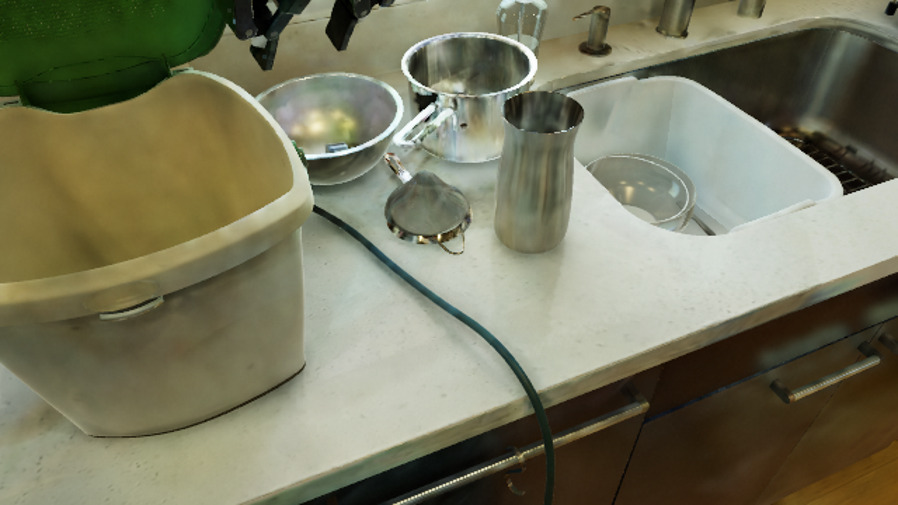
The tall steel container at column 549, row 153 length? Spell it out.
seventeen centimetres
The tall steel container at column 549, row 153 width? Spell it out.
eight centimetres
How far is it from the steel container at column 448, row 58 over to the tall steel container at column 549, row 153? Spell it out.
thirty-four centimetres
